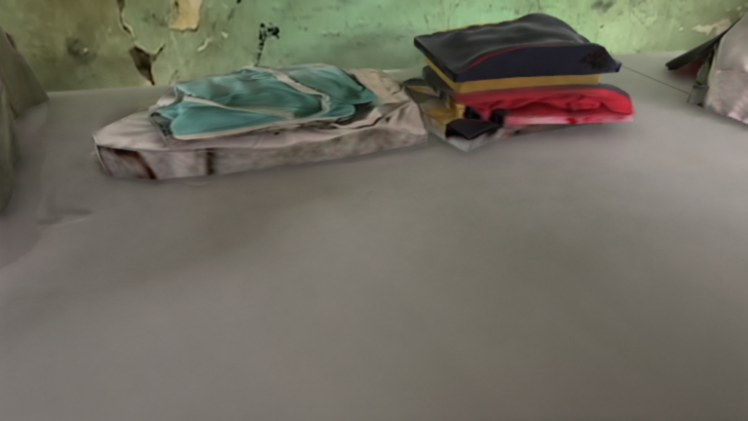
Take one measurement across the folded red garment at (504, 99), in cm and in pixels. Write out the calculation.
Actual size: about 16.6 cm
Edges: (433, 92), (635, 112)
Apparent size = sqrt((635 - 433)^2 + (112 - 92)^2) = 203 px
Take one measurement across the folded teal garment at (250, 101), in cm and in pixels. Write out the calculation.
Actual size: about 17.2 cm
Edges: (147, 117), (362, 84)
Apparent size = sqrt((362 - 147)^2 + (117 - 84)^2) = 218 px
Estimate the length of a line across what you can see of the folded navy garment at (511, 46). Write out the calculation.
Actual size: about 16.1 cm
Edges: (421, 52), (591, 42)
Apparent size = sqrt((591 - 421)^2 + (52 - 42)^2) = 170 px
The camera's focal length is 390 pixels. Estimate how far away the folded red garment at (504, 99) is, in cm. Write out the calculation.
Distance from the camera = focal length * actual size / apparent size = 390 * 16.6 / 203 = 31.9 cm
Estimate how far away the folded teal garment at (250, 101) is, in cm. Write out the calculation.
Distance from the camera = focal length * actual size / apparent size = 390 * 17.2 / 218 = 30.8 cm
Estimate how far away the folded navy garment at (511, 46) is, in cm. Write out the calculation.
Distance from the camera = focal length * actual size / apparent size = 390 * 16.1 / 170 = 36.9 cm
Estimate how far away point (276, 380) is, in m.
0.15
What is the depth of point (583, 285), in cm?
19.3
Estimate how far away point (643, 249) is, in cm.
21.3
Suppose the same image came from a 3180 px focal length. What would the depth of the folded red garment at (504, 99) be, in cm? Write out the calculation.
Distance from the camera = focal length * actual size / apparent size = 3180 * 16.6 / 203 = 260.0 cm
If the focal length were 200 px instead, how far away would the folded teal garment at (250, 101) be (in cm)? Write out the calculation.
Distance from the camera = focal length * actual size / apparent size = 200 * 17.2 / 218 = 15.8 cm
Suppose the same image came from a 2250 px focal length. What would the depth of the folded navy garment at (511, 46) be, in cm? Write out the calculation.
Distance from the camera = focal length * actual size / apparent size = 2250 * 16.1 / 170 = 213.1 cm
